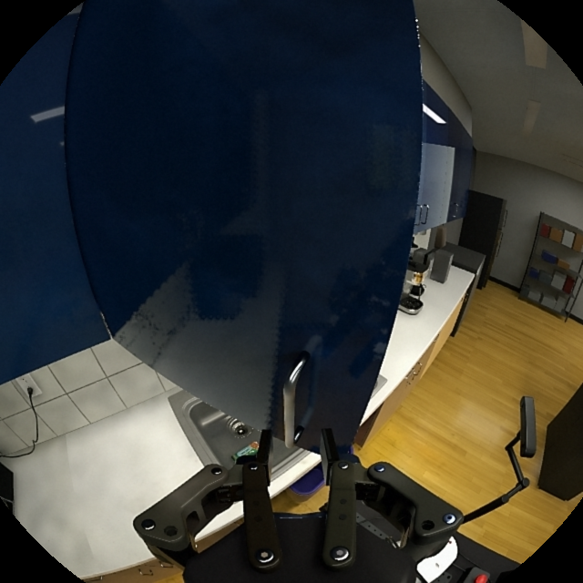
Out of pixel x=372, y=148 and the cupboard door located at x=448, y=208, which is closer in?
Pixel x=372, y=148
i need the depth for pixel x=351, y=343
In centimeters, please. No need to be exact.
15 centimeters
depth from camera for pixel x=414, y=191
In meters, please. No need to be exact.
0.10 meters
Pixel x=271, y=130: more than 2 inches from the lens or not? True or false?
True
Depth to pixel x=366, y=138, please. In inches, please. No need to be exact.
4 inches
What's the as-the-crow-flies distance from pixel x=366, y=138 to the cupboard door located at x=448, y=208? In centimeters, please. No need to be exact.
187 centimeters
